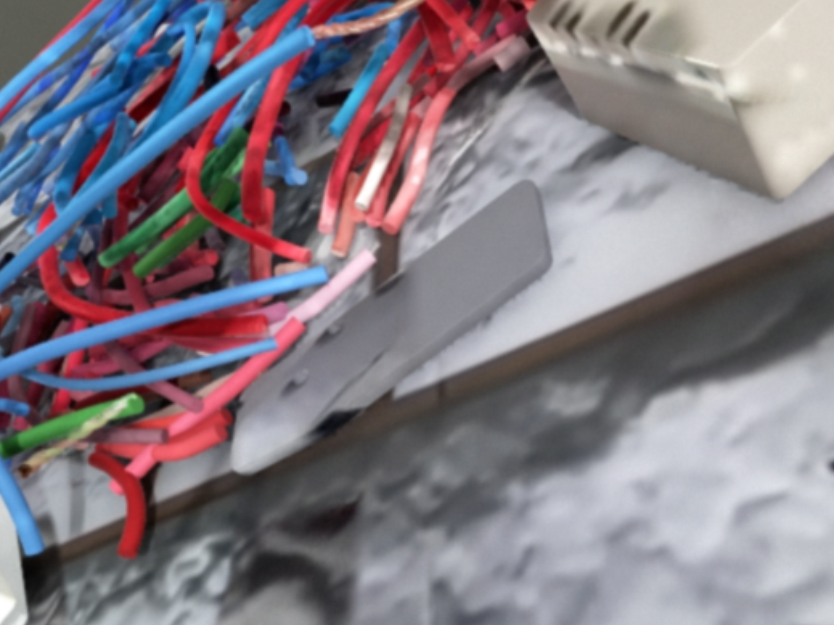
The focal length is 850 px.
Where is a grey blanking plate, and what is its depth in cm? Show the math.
Pixel: (445, 298)
Edges: (231, 452), (544, 217)
Apparent size = √((544 - 231)² + (452 - 217)²) = 391 px
Physical size ≈ 6.9 cm
Distance from the camera = focal length × physical size / apparent size = 850 × 6.9 / 391 = 15.0 cm
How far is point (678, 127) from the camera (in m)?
0.126
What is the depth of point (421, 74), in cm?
19.1
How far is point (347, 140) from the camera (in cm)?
16.8
